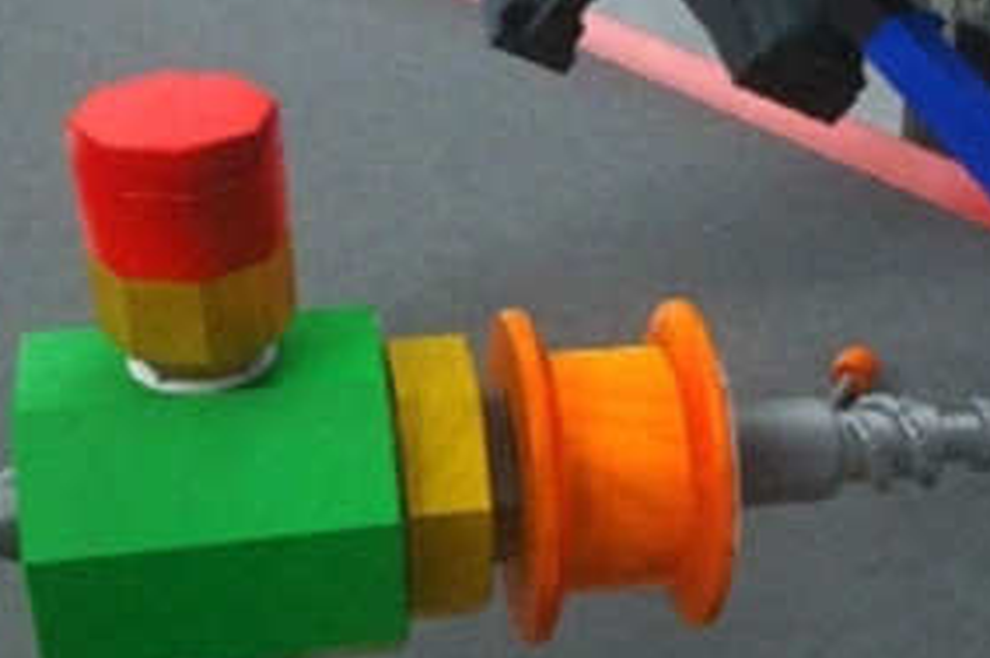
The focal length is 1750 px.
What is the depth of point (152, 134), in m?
0.142
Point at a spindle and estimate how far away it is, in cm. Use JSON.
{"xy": [771, 446], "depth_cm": 17.4}
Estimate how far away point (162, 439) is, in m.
0.152
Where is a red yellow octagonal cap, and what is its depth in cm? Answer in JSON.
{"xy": [204, 183], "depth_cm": 14.2}
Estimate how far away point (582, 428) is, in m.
0.164
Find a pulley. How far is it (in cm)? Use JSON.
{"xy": [596, 484], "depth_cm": 16.4}
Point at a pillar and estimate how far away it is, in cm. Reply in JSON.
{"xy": [295, 456], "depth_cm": 15.4}
